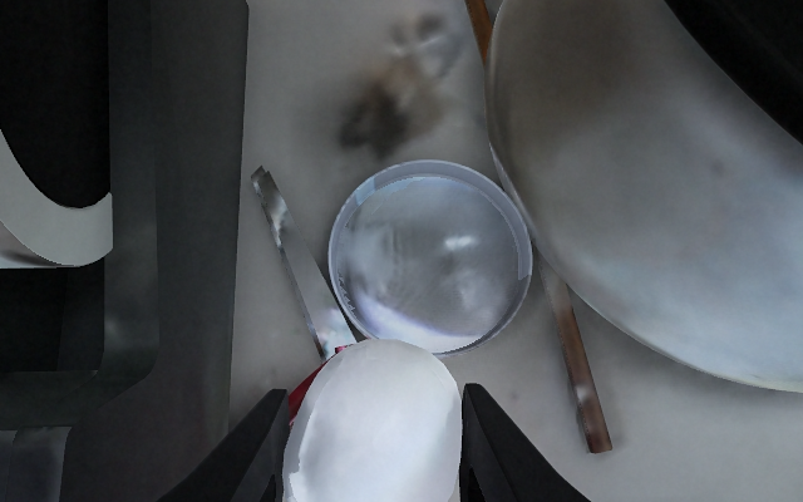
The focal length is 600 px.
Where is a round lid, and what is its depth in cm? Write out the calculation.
Location: (428, 290)
Opposite edges: (332, 226), (529, 286)
Size in the image = sqrt((529 - 332)^2 + (286 - 226)^2) = 206 px
True size: about 7.1 cm
Depth = focal length * true size / size in the image = 600 * 7.1 / 206 = 20.7 cm
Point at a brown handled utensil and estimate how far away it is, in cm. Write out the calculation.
Location: (565, 324)
Opposite edges: (547, 262), (602, 452)
Size in the image = sqrt((602 - 547)^2 + (452 - 262)^2) = 198 px
True size: about 6.6 cm
Depth = focal length * true size / size in the image = 600 * 6.6 / 198 = 20.0 cm
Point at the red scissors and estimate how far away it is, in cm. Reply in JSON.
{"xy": [303, 265], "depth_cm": 20.9}
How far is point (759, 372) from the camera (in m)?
0.175
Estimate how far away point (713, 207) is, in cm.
13.7
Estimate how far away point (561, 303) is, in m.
0.210
